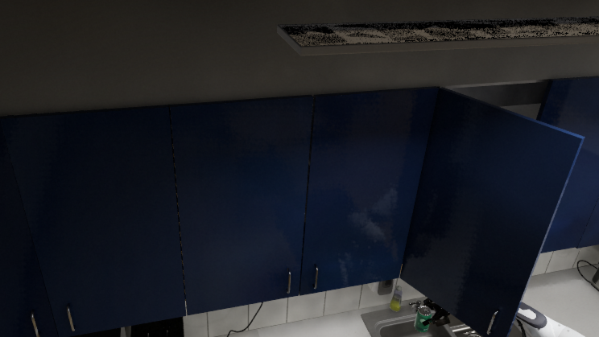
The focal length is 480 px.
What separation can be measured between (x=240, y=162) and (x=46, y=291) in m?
0.759

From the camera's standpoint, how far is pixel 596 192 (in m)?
2.132

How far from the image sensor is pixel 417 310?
2.041 m

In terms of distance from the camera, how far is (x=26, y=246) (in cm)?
144.4

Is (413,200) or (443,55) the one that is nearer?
(443,55)

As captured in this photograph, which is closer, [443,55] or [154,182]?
[154,182]

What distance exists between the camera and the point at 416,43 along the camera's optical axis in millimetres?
740

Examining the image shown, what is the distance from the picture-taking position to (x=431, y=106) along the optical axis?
1.639 meters

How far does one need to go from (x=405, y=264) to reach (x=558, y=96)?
847 millimetres

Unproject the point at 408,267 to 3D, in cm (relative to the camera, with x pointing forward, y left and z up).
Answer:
(197.1, -43.7, -39.8)

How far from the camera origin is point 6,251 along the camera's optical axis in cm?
143.1

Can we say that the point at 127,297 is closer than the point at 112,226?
No

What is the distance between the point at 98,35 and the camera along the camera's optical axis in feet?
4.036

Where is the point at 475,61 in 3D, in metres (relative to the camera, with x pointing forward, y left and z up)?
(1.628, -0.584, 0.357)

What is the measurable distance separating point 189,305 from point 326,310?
996mm

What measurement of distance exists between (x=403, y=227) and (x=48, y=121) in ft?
4.217

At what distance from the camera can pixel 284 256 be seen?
1778 mm
